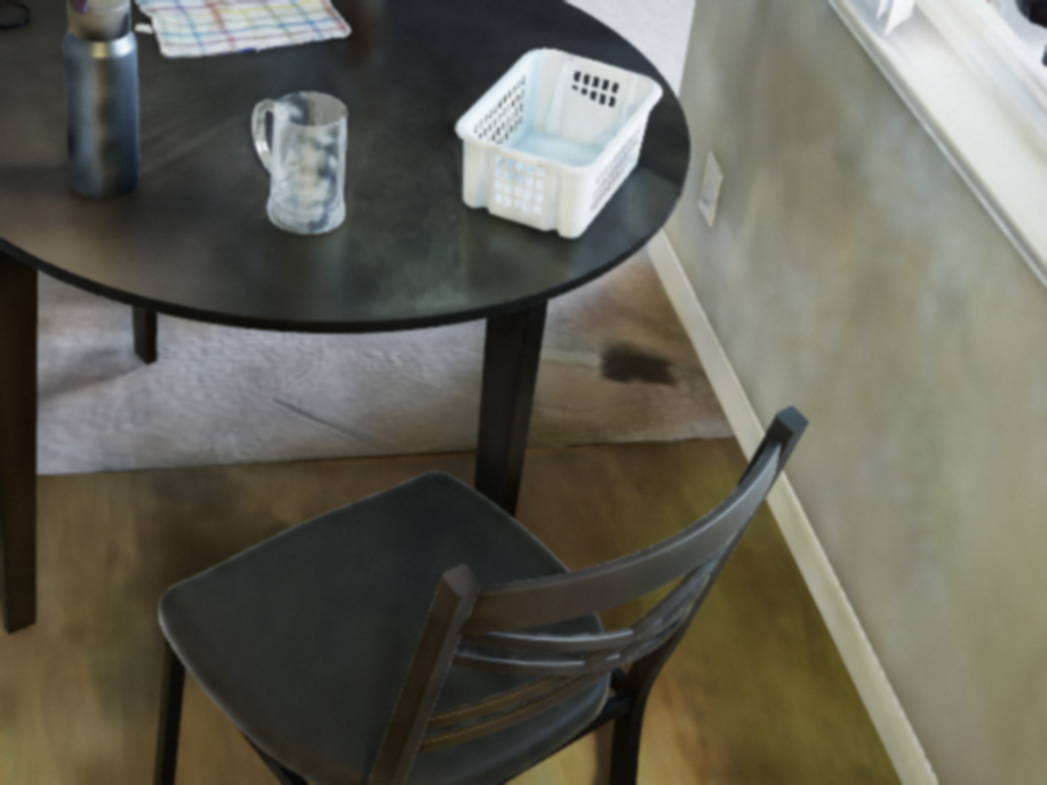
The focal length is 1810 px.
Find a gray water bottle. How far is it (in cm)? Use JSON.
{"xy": [113, 159], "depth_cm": 221.7}
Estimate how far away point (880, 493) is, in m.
2.67
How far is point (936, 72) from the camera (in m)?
2.48
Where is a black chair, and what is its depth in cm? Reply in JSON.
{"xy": [377, 632], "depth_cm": 209.0}
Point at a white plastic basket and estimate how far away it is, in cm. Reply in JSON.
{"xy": [529, 188], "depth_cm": 226.5}
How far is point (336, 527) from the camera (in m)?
2.23
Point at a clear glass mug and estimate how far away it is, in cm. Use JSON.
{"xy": [311, 172], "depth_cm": 218.7}
